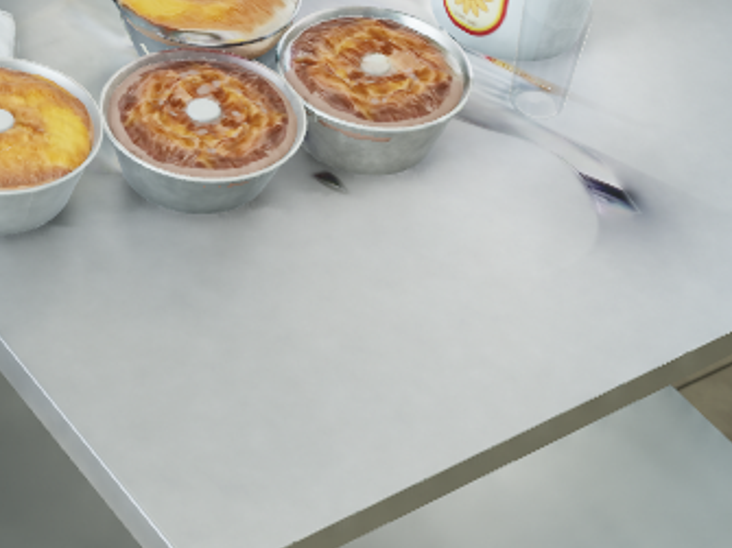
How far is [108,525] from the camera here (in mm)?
2719

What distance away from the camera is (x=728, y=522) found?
2.856 meters

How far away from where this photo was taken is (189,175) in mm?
2142

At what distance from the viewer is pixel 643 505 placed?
285.8 cm

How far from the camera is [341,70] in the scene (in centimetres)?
227.1

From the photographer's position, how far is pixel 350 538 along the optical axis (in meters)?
1.992

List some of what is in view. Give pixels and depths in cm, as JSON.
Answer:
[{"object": "dark ring cake", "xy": [258, 125], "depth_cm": 219.6}, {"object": "cake tin", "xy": [193, 193], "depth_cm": 216.4}]

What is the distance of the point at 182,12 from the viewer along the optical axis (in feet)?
7.563

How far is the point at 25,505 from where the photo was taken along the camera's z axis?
8.936ft

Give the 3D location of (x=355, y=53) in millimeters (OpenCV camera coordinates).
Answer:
(-11, -219, 2297)
